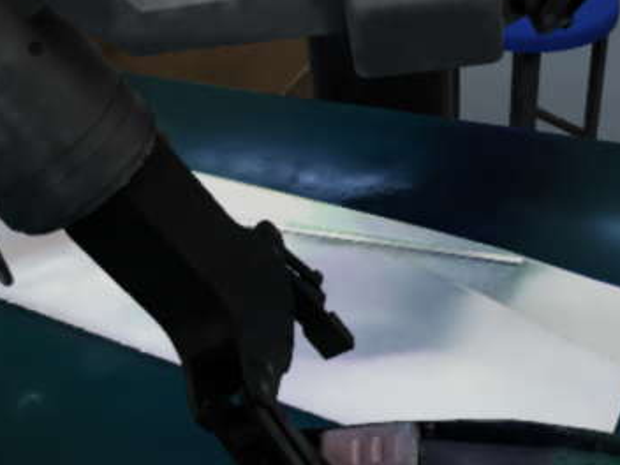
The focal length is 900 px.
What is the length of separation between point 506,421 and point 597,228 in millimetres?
220

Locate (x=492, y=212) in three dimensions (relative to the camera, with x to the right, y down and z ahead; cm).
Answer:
(12.5, -1.4, 60.8)

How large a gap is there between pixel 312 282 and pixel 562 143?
1.118 feet

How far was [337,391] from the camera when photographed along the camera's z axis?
497 mm

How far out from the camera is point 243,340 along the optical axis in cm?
30.8

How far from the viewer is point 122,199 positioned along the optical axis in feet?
0.924

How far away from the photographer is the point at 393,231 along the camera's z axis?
23.46 inches

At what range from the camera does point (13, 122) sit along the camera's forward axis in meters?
0.256

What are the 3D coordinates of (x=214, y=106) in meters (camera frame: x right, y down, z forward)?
(-0.078, -0.104, 0.749)

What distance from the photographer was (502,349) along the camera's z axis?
507 millimetres

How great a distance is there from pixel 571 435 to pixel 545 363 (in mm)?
85

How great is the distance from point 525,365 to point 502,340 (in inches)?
0.87

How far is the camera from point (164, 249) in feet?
0.960

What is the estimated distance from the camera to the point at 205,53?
65.08 inches
